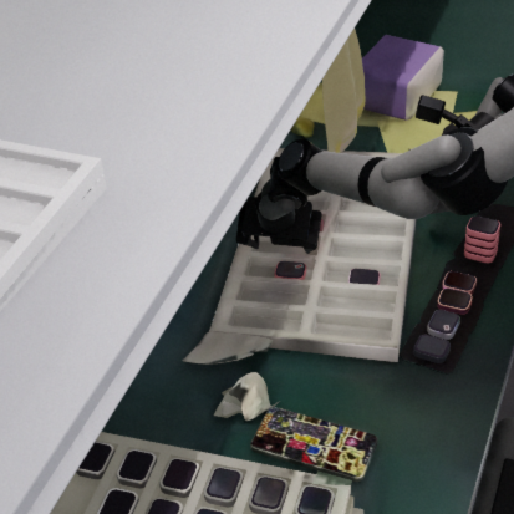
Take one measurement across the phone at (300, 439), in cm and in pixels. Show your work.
True size ≈ 16.5 cm
Opposite edges: (258, 427), (370, 459)
Apparent size = sqrt((370 - 258)^2 + (459 - 427)^2) = 116 px
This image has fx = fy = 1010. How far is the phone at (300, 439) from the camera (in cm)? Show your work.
Depth = focal length * true size / apparent size = 1010 * 16.5 / 116 = 143.7 cm
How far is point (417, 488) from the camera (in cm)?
135.5
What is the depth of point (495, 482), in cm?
202.2
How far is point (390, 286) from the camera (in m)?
1.61
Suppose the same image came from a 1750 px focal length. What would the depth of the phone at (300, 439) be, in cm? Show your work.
Depth = focal length * true size / apparent size = 1750 * 16.5 / 116 = 248.9 cm
